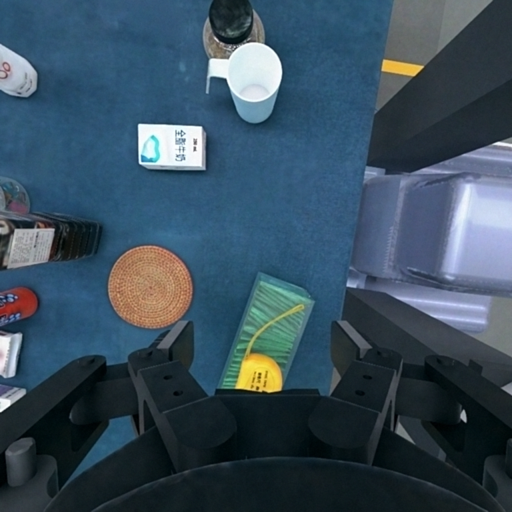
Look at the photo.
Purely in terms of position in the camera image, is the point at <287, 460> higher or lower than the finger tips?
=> lower
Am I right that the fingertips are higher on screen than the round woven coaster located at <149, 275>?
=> no
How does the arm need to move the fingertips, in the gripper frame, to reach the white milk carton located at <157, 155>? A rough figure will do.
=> left by 7 inches, then up by 7 inches, then forward by 13 inches
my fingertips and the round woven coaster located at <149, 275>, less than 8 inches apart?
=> no
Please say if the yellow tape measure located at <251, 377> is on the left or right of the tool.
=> left
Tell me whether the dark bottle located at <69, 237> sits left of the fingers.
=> yes
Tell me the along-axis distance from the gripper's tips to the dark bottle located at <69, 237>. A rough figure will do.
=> around 11 inches
